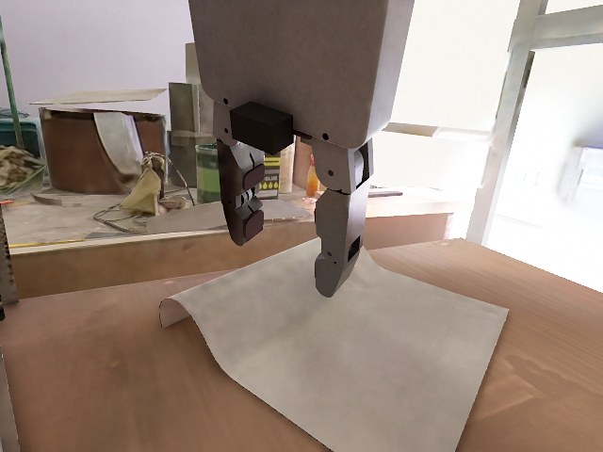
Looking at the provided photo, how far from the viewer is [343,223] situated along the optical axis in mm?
281

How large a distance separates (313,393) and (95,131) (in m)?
1.323

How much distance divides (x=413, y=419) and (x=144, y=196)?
44.52 inches

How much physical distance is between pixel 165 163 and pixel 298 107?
152.7 cm

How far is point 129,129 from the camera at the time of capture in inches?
51.74

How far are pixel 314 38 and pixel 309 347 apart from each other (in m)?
0.237

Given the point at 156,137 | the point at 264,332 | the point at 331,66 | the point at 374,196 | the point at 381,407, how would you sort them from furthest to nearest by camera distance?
the point at 156,137 → the point at 374,196 → the point at 264,332 → the point at 381,407 → the point at 331,66

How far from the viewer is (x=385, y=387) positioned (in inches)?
10.58

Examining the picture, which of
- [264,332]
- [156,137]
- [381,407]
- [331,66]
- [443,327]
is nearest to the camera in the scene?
[331,66]

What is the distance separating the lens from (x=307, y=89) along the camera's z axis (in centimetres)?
23.3

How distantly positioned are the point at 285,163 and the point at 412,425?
52.58 inches

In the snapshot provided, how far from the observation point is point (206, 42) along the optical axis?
0.870 ft

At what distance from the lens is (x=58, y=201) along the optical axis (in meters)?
1.228

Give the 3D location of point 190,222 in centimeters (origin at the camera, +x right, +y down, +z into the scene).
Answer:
(-33.1, -1.0, 106.4)

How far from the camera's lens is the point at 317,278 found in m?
0.344

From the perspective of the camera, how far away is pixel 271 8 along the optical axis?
21.8cm

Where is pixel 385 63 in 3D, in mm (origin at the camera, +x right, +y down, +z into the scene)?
(49, -94, 206)

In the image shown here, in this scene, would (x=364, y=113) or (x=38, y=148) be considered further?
(x=38, y=148)

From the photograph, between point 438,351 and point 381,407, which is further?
point 438,351

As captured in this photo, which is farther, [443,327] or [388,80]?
[443,327]

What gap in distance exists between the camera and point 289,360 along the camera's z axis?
11.42 inches

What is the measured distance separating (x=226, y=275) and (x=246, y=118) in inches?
6.42

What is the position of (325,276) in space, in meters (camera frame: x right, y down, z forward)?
(0.023, 0.047, 0.334)
